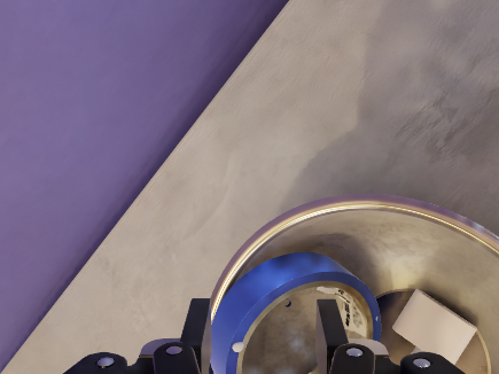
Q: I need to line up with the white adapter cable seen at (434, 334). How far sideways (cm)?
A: 9.3 cm to the right, approximately.
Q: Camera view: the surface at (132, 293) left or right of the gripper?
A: My answer: left.
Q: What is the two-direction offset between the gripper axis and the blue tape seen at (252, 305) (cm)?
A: Move 0.5 cm to the left and 2.1 cm down.
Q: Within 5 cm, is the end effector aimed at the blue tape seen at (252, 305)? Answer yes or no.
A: yes
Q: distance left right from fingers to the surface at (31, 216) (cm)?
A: 15.7 cm to the left, more or less.
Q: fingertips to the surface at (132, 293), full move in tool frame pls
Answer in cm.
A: The hand-frame displacement from the fingertips to the surface at (132, 293) is 10.0 cm to the left, 8.0 cm down and 21.5 cm forward.
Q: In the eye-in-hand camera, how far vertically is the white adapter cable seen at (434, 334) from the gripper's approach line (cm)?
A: Move 4.9 cm down.
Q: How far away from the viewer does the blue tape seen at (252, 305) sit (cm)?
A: I'd estimate 27.6 cm.
